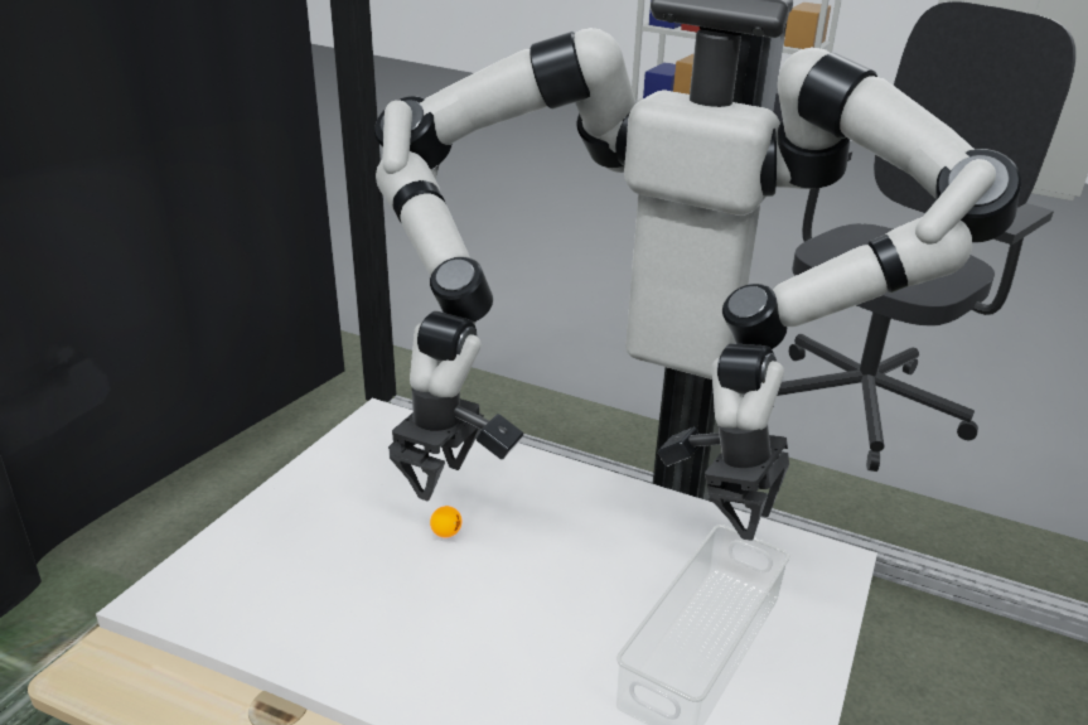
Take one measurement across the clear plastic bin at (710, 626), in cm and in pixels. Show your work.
Actual size ~ 11.9 cm
Edge pixels: (655, 602), (745, 655)
Apparent size = sqrt((745 - 655)**2 + (655 - 602)**2) = 104 px
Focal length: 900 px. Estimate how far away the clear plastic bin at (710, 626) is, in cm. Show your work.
Distance from the camera = focal length * actual size / apparent size = 900 * 11.9 / 104 = 103.0 cm
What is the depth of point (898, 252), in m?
0.98
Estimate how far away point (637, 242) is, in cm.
132.7
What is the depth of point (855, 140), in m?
1.09
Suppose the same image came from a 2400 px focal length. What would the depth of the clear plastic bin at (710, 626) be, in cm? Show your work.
Distance from the camera = focal length * actual size / apparent size = 2400 * 11.9 / 104 = 274.6 cm
